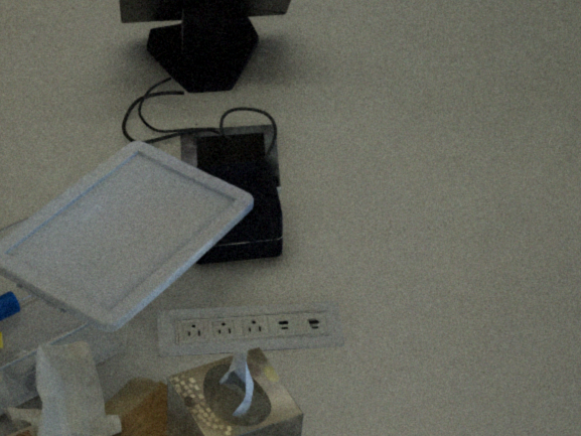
[INFO] the white bin lid at pixel (143, 248) z distance from camera: 2.0m.
[INFO] Euclidean the white bin lid at pixel (143, 248)–the white crumpled paper at pixel (71, 428): 0.3m.
[INFO] spatial distance pixel (282, 265) to pixel (48, 86): 0.5m.
[INFO] pixel (358, 248) depth (from camera): 2.1m.
[INFO] deeper of the white crumpled paper at pixel (71, 428) and pixel (463, 100): Pixel (463, 100).
[INFO] real distance pixel (463, 100) to pixel (212, 51): 0.4m.
